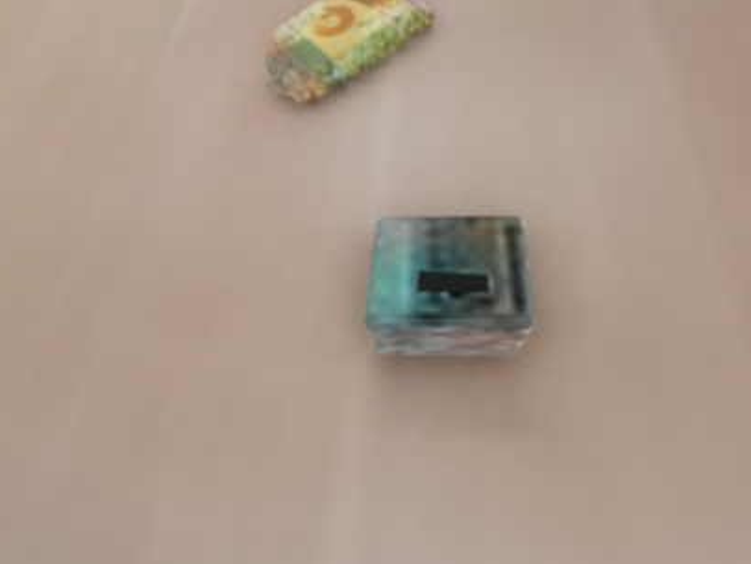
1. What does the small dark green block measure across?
1.3 in
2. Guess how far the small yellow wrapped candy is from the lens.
5.7 in
